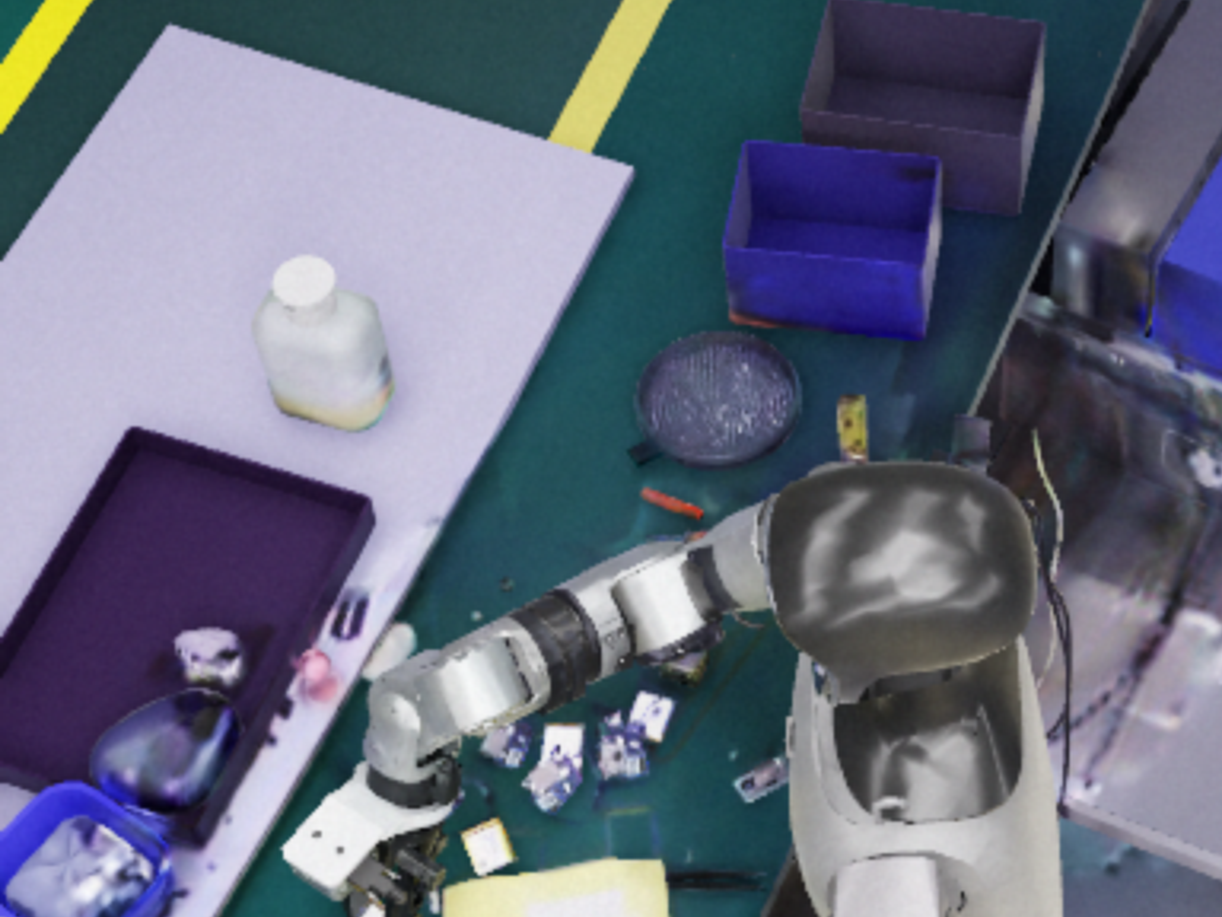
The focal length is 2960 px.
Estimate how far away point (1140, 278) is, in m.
2.317
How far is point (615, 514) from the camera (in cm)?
213.2
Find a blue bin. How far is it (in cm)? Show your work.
Position in the image: (854, 249)
Edge pixels: (726, 230), (938, 249)
Apparent size = √((938 − 726)² + (249 − 230)²) = 213 px
True size ≈ 15.8 cm
Distance from the camera = focal length × true size / apparent size = 2960 × 15.8 / 213 = 219.6 cm
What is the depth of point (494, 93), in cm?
236.7
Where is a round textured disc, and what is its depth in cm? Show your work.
Position in the image: (746, 418)
Edge pixels: (634, 401), (801, 401)
Apparent size = 801 − 634 = 167 px
True size ≈ 12.3 cm
Distance from the camera = focal length × true size / apparent size = 2960 × 12.3 / 167 = 218.0 cm
